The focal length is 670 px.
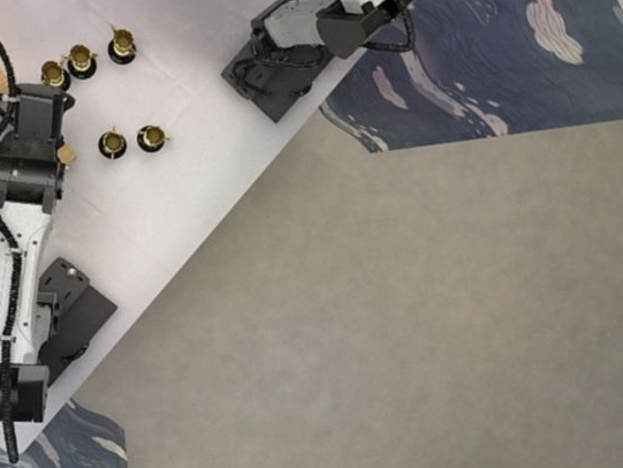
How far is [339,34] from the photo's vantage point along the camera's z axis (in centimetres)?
85.2

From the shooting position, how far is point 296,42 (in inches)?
40.77

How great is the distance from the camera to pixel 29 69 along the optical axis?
1.123 metres

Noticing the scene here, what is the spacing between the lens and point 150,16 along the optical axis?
117.6 centimetres

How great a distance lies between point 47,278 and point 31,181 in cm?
40.6

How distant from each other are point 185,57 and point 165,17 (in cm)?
7.5

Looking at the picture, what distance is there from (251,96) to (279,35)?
0.179m

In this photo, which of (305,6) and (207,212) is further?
(207,212)

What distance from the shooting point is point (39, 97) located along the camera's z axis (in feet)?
2.600

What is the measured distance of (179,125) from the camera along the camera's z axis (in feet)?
3.946

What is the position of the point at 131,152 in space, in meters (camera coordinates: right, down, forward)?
(-0.318, -0.143, 1.181)

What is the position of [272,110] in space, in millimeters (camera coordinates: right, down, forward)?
(-73, -228, 1236)

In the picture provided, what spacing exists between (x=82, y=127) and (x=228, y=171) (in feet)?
0.868

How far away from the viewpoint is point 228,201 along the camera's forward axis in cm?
123.8

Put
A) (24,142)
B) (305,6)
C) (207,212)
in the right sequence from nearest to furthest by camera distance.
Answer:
(24,142) < (305,6) < (207,212)

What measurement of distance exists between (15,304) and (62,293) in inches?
17.17

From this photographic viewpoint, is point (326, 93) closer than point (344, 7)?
No

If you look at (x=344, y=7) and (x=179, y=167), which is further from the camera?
(x=179, y=167)

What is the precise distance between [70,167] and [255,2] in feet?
1.458

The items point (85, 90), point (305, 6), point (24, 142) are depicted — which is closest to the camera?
point (24, 142)

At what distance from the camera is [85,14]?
1.144 meters

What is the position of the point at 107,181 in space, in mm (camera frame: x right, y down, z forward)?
(-358, -92, 1172)

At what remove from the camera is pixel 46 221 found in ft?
2.505
